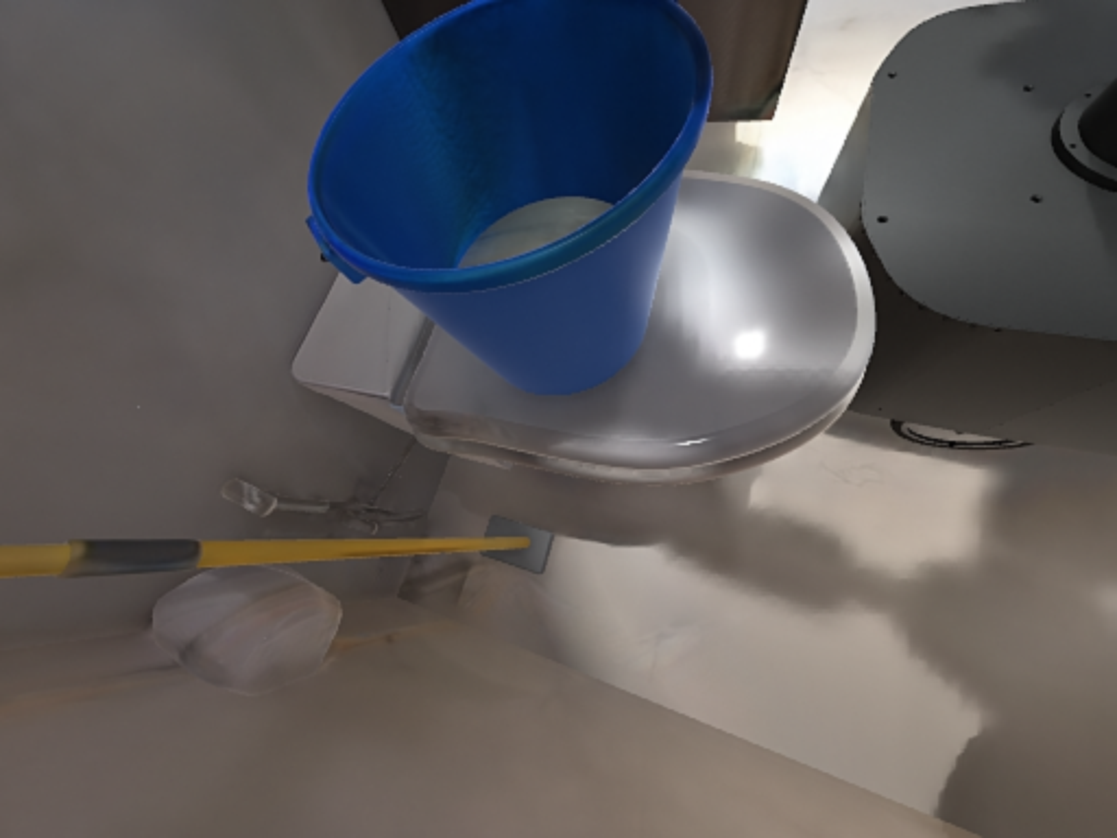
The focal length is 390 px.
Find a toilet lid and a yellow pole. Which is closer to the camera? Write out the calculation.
Toilet lid: pixel (718, 315), depth ~ 42.8 cm
Yellow pole: pixel (40, 561), depth ~ 24.5 cm
Comparison: 24.5 < 42.8
Closer to the camera: yellow pole
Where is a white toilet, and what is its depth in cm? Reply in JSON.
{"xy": [354, 358], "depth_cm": 51.6}
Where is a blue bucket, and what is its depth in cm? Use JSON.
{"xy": [520, 151], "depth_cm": 38.6}
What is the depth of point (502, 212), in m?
0.43
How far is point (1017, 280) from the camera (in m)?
0.44
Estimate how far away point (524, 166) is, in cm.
40.0
